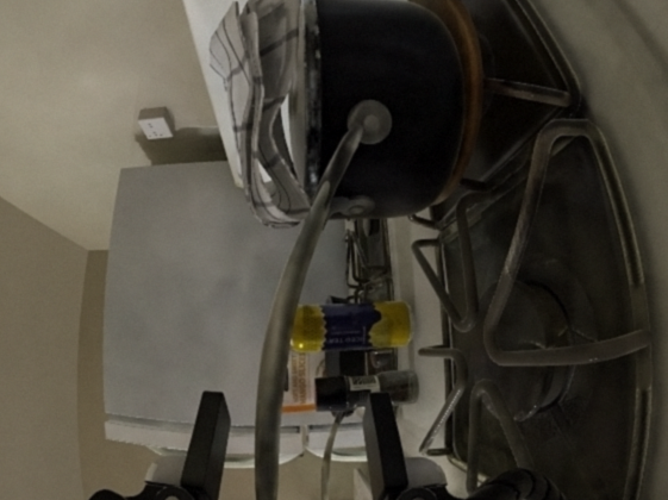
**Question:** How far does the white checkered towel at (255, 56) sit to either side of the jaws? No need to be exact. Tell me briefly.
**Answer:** About 2 centimetres left.

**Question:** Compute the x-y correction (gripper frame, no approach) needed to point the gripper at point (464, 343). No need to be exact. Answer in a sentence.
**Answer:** Move 15 centimetres right and 11 centimetres down.

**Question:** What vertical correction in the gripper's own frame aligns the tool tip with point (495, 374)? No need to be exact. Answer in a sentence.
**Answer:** Move 6 centimetres down.

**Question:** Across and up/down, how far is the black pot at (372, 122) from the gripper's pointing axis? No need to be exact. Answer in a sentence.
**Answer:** It's 4 centimetres right and 8 centimetres up.

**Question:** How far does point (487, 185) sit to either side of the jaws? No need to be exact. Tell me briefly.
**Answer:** About 13 centimetres right.

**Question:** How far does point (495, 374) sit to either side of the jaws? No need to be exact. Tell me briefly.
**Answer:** About 13 centimetres right.

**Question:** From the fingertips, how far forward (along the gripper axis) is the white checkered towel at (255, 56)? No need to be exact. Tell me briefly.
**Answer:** 10 centimetres.

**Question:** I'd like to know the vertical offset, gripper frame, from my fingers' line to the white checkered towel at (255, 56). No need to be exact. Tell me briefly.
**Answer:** A correction of 11 centimetres up.

